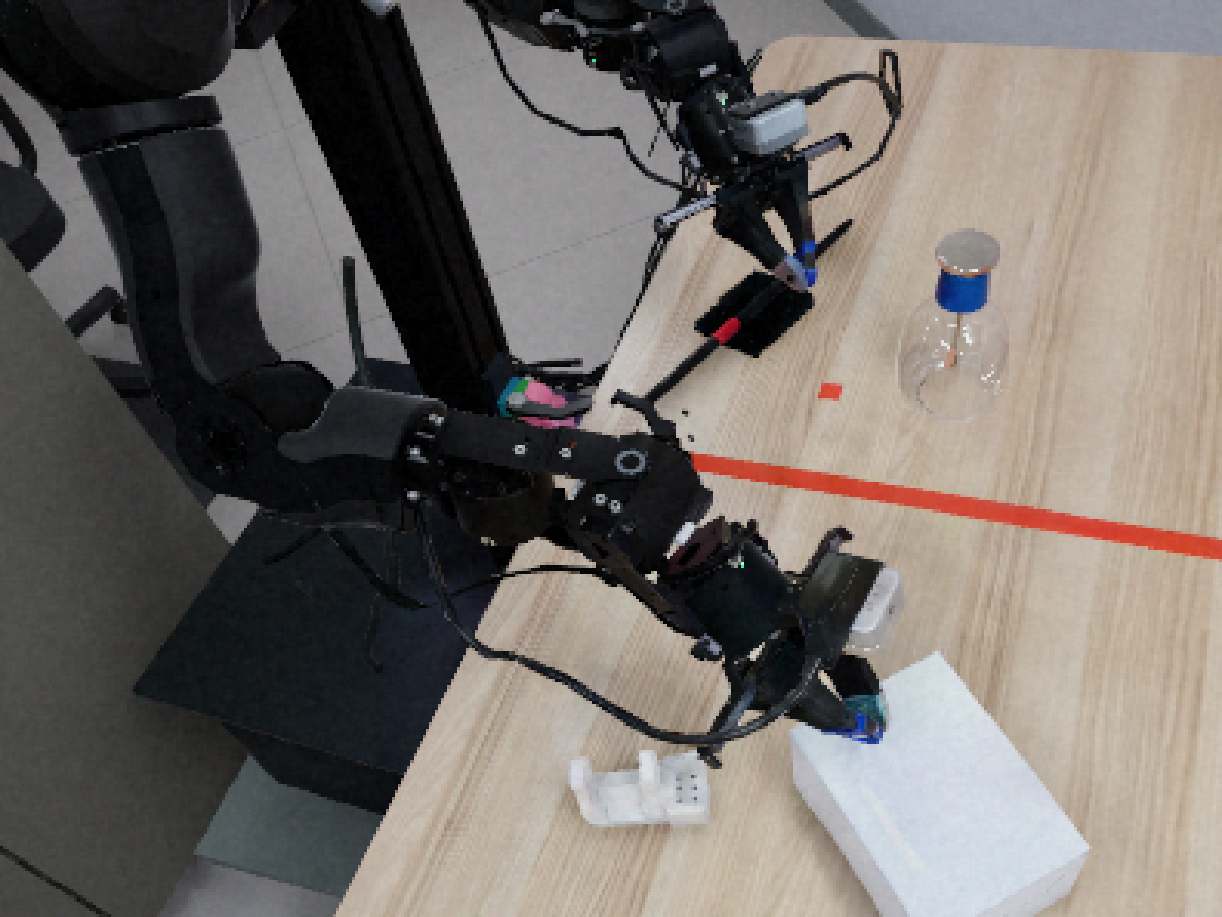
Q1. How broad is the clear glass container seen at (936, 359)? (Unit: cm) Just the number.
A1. 9.2

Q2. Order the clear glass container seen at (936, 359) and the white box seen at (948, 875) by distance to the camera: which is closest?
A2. white box

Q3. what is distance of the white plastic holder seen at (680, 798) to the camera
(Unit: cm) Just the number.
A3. 78.1

